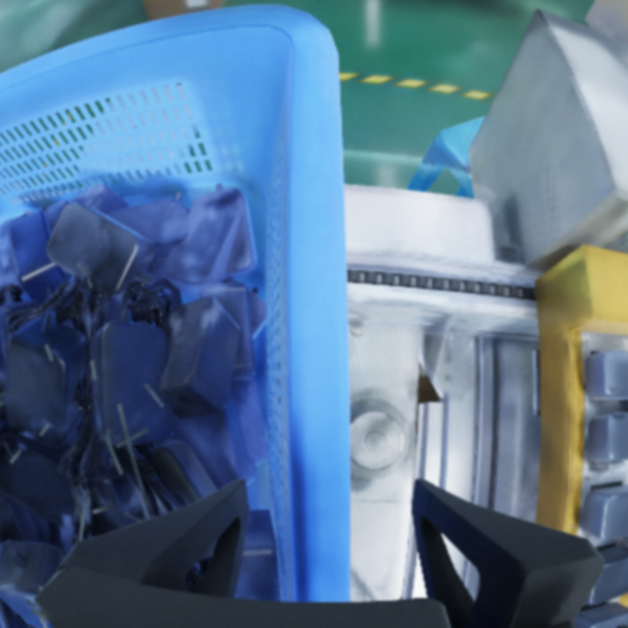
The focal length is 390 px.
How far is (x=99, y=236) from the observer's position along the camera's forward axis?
0.19 m

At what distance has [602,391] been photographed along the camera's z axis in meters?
0.24

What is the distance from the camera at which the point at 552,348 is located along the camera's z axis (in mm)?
306

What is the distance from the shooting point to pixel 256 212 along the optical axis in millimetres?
264

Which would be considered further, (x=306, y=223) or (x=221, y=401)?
(x=221, y=401)

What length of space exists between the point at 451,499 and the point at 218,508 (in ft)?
0.21

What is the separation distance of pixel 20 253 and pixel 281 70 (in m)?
0.19

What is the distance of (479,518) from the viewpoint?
0.08 meters

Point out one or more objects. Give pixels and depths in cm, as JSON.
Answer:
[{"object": "blue basket", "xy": [155, 268], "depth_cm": 23.6}]

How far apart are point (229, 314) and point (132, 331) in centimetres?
6.3

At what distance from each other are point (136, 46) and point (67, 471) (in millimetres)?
208

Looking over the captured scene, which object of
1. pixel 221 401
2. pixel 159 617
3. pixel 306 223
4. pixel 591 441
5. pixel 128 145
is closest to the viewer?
pixel 159 617

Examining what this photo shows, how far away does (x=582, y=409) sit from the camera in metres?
0.26

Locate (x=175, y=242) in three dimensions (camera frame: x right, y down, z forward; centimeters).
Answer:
(-8.8, -4.6, 23.6)

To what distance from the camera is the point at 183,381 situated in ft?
0.57

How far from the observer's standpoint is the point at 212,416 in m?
0.20

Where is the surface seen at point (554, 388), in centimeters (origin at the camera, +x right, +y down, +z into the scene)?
(21.0, 6.3, 29.6)

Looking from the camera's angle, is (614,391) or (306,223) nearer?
(306,223)
